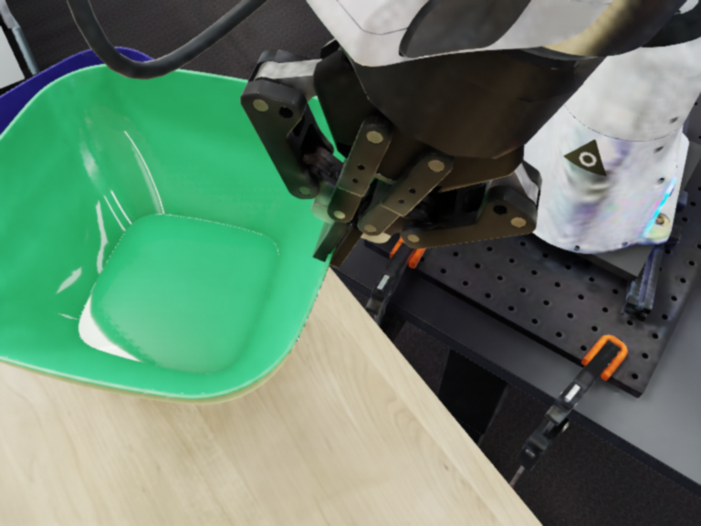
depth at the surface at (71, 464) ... 50 centimetres.
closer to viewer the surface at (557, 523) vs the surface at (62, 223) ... The surface at (62, 223).
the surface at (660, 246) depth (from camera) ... 72 centimetres.
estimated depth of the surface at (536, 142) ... 68 centimetres.
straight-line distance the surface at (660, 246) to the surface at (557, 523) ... 81 centimetres.
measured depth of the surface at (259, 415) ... 53 centimetres.
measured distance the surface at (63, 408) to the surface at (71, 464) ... 4 centimetres.
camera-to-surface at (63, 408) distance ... 53 centimetres.
